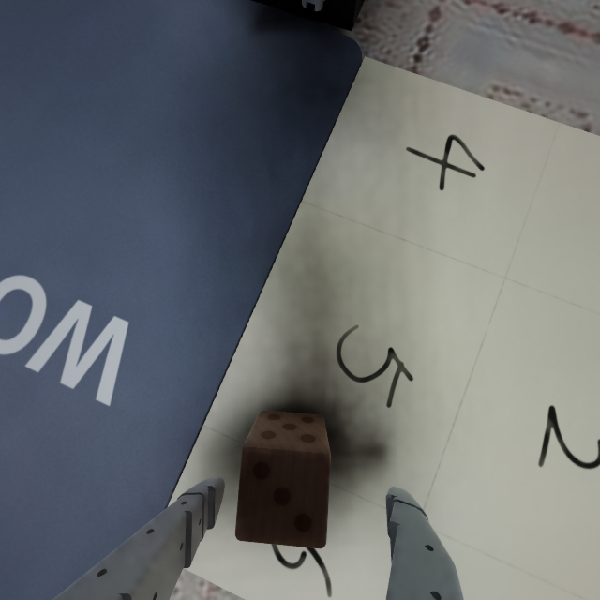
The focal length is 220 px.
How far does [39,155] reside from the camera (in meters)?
0.114

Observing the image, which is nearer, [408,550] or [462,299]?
[408,550]

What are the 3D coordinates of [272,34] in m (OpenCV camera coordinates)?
(-0.015, -0.142, 0.117)

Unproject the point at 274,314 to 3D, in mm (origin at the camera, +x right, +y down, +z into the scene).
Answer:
(-12, 7, 104)

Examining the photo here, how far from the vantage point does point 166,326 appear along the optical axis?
104 millimetres

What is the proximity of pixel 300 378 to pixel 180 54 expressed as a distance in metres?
0.180

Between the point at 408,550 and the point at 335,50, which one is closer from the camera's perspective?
the point at 408,550

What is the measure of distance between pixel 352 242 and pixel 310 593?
15.5cm

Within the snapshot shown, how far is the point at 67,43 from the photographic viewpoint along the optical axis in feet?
0.393

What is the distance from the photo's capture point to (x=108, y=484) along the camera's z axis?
9.9cm

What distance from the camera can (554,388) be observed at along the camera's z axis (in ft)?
0.321

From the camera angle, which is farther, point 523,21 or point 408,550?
point 523,21

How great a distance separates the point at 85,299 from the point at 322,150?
13.8 centimetres

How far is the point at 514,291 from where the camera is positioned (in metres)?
0.102

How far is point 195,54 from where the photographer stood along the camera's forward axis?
0.384ft

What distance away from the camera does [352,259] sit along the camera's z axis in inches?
4.15

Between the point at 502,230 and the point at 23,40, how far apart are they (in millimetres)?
273
